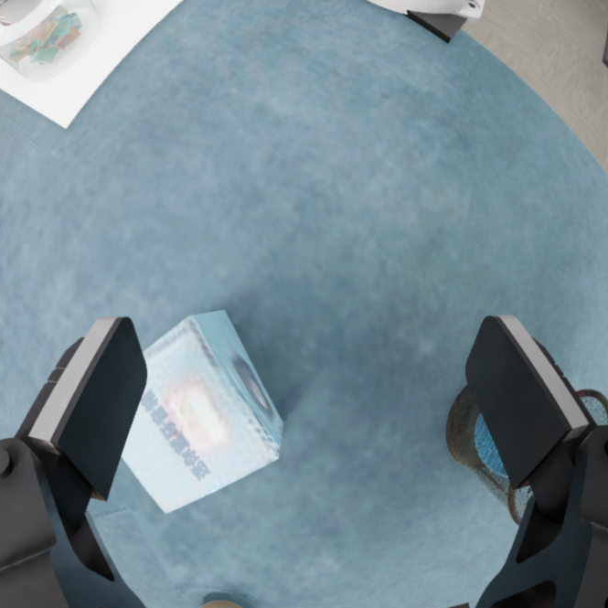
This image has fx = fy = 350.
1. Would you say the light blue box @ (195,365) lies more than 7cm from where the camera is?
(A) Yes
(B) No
A
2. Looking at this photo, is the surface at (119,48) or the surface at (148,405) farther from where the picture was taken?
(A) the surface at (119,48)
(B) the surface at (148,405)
A
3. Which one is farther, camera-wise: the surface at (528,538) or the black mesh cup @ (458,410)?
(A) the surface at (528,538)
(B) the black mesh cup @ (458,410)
B
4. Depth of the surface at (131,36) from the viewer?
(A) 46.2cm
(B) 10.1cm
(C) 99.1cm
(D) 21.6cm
D
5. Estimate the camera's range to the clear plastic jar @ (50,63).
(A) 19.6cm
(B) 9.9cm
A
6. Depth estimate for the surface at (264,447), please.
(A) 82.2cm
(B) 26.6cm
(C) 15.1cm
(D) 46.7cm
C
